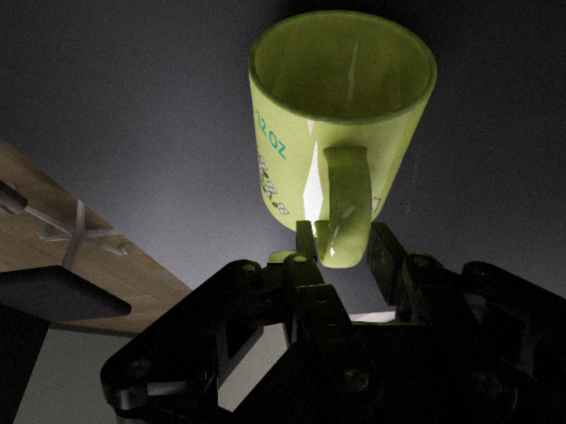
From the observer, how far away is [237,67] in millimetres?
212

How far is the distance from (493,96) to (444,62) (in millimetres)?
48

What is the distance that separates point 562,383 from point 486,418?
0.170 feet

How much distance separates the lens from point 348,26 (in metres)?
0.19

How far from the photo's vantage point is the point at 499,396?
6.6 centimetres

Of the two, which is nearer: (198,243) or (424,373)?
(424,373)

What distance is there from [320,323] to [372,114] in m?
0.17

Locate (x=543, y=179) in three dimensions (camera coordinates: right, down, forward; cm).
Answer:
(22.1, -2.8, 29.8)

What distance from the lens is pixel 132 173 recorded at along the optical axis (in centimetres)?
29.5

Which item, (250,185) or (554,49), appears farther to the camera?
(250,185)

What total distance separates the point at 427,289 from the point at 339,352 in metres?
0.04

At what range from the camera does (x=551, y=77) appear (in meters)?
0.22

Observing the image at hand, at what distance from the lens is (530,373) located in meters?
0.10

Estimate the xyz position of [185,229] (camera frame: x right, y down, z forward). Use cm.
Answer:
(-10.3, 1.9, 37.0)

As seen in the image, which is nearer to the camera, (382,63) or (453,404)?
(453,404)

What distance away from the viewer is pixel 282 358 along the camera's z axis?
3.45 inches

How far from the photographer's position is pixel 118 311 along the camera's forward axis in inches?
60.21

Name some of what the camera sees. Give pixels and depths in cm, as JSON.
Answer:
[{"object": "lime-green mug", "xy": [338, 145], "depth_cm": 14.7}]
